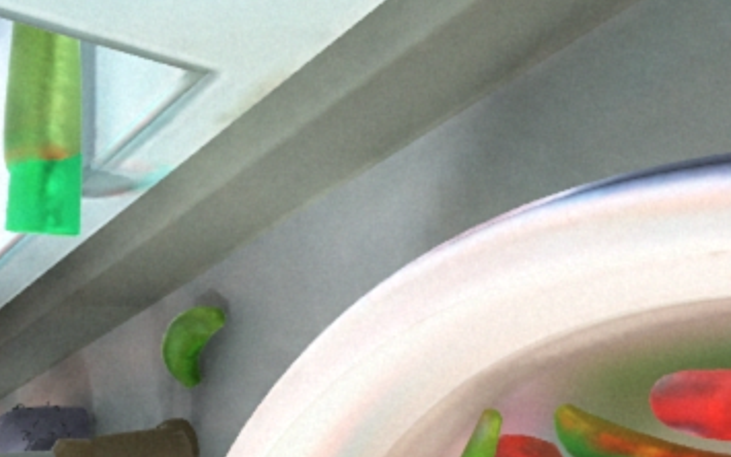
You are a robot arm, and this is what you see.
[request] depth of the point at (270, 441)
Round it. Spell it out.
[reply] fourteen centimetres
[request] depth of the green tube at pixel (38, 122)
Round it. Spell it out.
[reply] twenty-five centimetres
[request] depth of the point at (719, 165)
Round it. Spell it out.
[reply] eight centimetres
